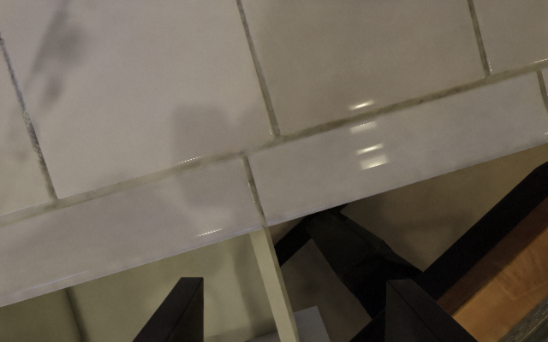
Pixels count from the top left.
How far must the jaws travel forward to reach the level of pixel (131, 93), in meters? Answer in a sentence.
The approach-axis offset between the TCP and pixel (131, 93) is 0.056 meters.
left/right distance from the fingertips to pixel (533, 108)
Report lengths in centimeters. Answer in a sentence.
The horizontal offset in the image from the tool tip to pixel (533, 108) is 12.7 centimeters to the right.
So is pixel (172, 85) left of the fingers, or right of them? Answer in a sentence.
From the hand's current position, pixel (172, 85) is to the left.
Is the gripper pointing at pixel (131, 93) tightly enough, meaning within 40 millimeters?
no
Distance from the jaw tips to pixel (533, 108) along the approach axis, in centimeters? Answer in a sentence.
Along where the gripper points, the separation between its tips and pixel (533, 108) is 6.5 centimeters.
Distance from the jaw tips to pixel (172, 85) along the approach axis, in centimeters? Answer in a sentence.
The fingertips would come level with pixel (172, 85) after a forward move of 5.7 centimeters.
